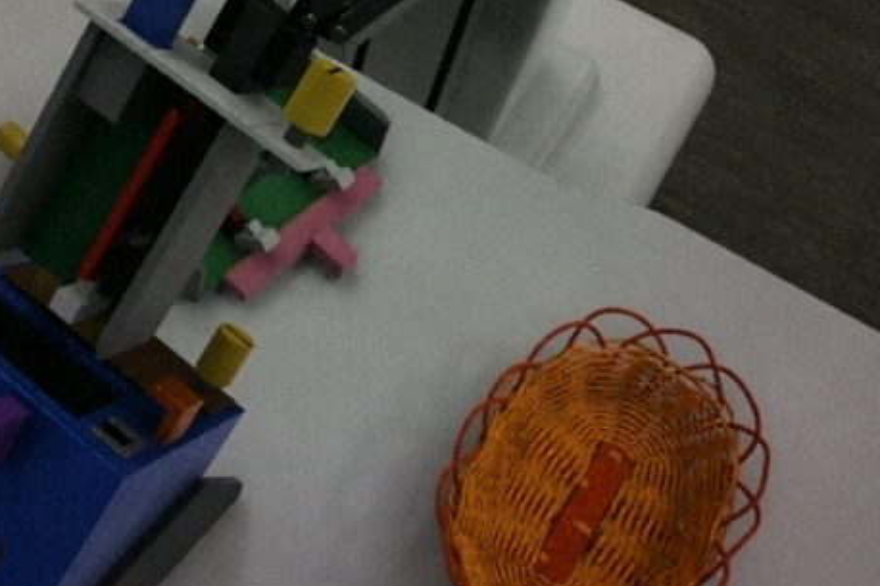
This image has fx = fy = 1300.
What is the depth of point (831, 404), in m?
0.628
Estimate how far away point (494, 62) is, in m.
1.085
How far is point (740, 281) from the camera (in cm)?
66.3
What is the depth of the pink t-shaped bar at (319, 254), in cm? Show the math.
Real span ≈ 3.7 cm
Opposite edges: (292, 221), (339, 279)
Span in the image = √((339 - 292)² + (279 - 221)²) = 75 px
Distance from the camera = focal length × real span / span in the image = 1300 × 3.7 / 75 = 64.1 cm
